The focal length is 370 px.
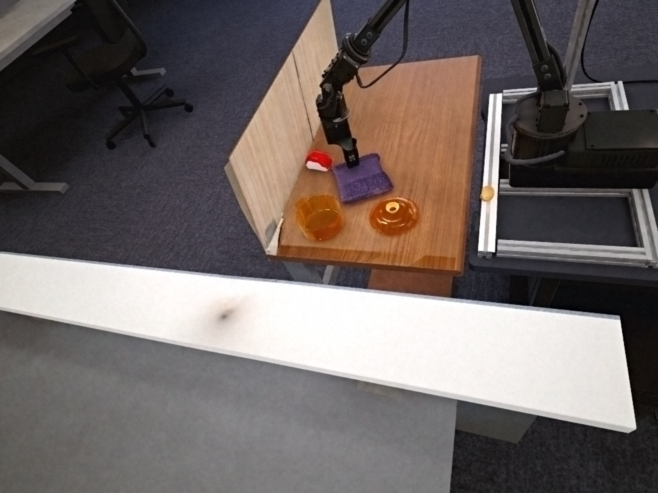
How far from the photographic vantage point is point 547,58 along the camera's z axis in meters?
0.493

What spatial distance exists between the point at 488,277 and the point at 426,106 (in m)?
0.730

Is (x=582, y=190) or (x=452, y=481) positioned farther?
(x=452, y=481)

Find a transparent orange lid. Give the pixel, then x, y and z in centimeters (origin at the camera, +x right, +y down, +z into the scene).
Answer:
(391,217), at (10.8, -5.1, 64.9)

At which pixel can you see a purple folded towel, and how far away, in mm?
(364, 181), 713 mm

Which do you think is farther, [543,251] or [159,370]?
[159,370]

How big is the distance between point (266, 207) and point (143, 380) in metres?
0.357

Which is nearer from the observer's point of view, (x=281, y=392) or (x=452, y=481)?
(x=281, y=392)

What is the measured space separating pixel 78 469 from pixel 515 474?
0.993m

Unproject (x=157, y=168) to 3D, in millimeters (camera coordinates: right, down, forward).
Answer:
(-1051, -478, 2285)

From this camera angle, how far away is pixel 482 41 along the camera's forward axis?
2149mm

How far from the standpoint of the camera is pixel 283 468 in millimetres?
481

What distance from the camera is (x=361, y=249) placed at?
2.116ft

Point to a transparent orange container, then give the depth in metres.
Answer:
(320,224), 0.701 metres

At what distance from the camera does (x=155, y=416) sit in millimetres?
570

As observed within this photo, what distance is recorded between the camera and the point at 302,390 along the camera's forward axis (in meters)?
0.533

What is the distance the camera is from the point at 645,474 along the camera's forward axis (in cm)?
91.1

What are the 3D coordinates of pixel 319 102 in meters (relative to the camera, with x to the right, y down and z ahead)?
(-0.017, -0.250, 0.647)

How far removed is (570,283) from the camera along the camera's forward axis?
0.570m

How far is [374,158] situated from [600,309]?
756mm
